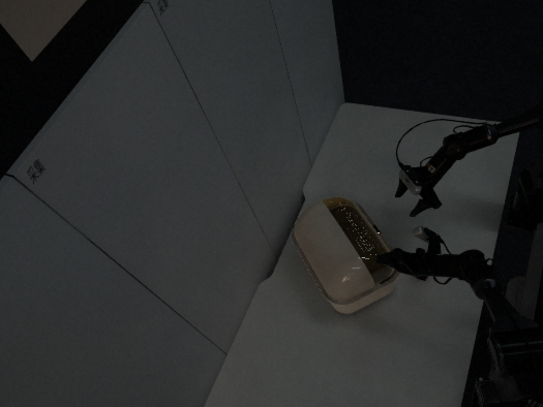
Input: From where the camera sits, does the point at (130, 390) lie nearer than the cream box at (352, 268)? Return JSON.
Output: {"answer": true}
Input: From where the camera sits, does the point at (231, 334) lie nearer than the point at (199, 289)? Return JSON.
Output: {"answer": false}
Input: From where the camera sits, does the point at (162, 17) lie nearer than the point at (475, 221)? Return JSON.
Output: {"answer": true}
